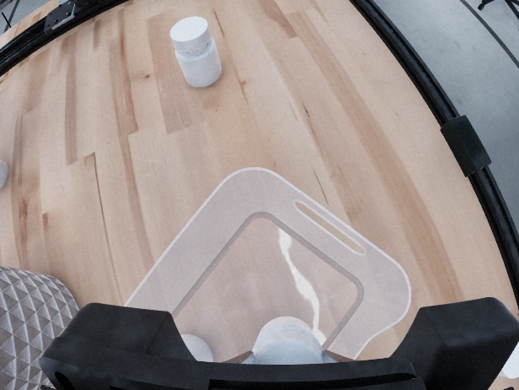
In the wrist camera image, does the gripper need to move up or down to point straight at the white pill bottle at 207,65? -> Up
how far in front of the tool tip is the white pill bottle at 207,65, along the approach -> About 200 mm
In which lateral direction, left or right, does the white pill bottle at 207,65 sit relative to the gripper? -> Left
